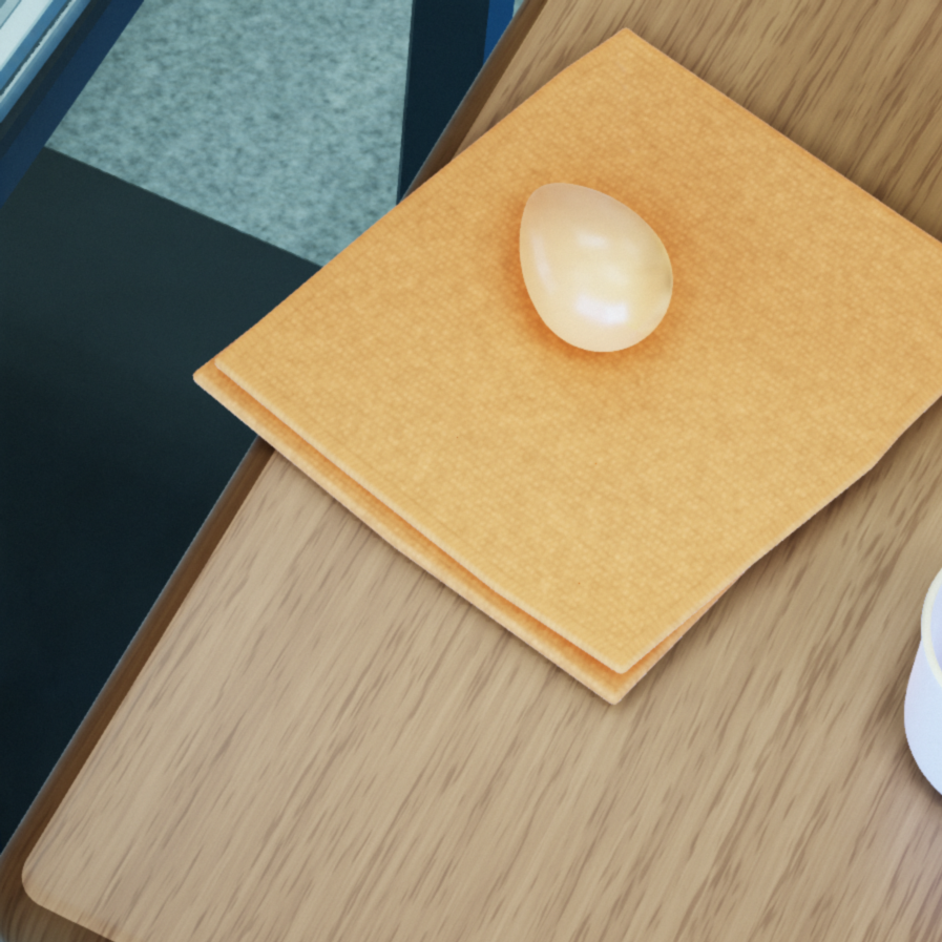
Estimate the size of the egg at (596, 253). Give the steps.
Real size ~ 3.6 cm
Edge pixels: (596, 191), (596, 351)
Apparent size = 351 - 191 = 160 px
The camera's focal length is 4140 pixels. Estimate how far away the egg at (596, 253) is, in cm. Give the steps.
Depth = focal length * real size / apparent size = 4140 * 3.6 / 160 = 93.2 cm
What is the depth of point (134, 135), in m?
1.817
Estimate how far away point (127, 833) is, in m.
0.857
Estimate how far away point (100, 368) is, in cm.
157.5
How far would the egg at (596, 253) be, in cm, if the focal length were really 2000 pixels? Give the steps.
Depth = focal length * real size / apparent size = 2000 * 3.6 / 160 = 45.0 cm
